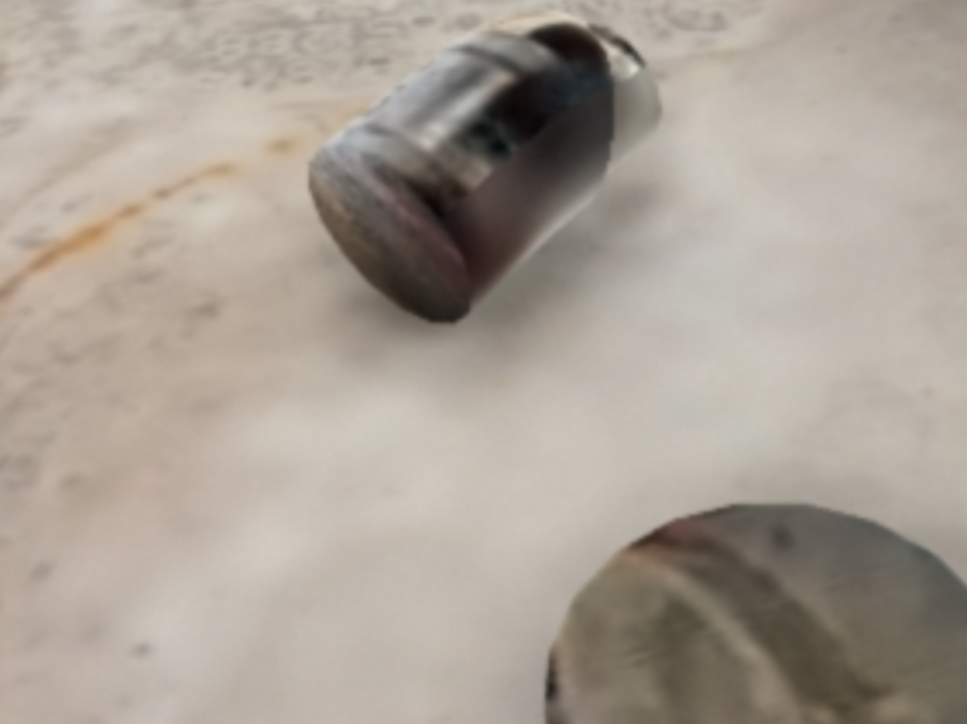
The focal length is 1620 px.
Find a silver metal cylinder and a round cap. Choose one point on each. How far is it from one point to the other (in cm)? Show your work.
Silver metal cylinder: pixel (474, 197), depth ≈ 20.7 cm
Round cap: pixel (872, 718), depth ≈ 14.7 cm
Difference across the image ≈ 6.3 cm
Depth difference = 20.7 - 14.7 = 6.0 cm
Distance = sqrt(difference across the image^2 + depth difference^2) = sqrt(6.3^2 + 6.0^2) = 8.7 cm
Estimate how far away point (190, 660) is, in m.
0.19
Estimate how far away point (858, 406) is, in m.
0.20
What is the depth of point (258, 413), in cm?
21.7
